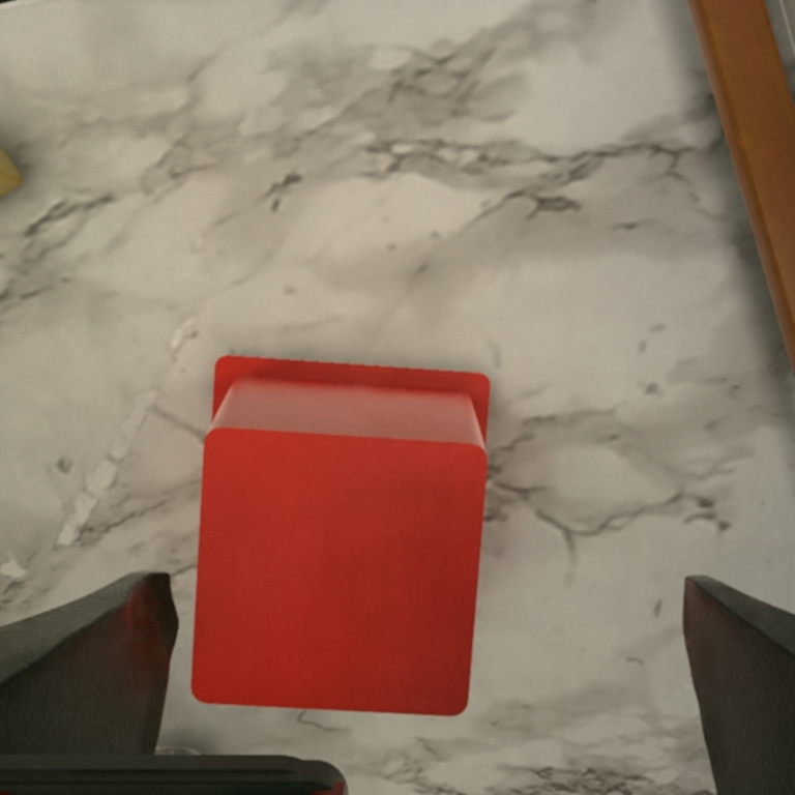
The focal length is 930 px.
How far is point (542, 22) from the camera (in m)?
0.298
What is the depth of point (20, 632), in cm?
12.0
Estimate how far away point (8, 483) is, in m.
0.305
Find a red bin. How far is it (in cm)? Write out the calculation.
Position in the image: (359, 620)
Endpoints: (198, 528), (481, 544)
Span in pixels = sqrt((481 - 198)^2 + (544 - 528)^2) = 283 px
Real span: about 6.6 cm
Distance from the camera = focal length * real span / span in pixels = 930 * 6.6 / 283 = 21.7 cm
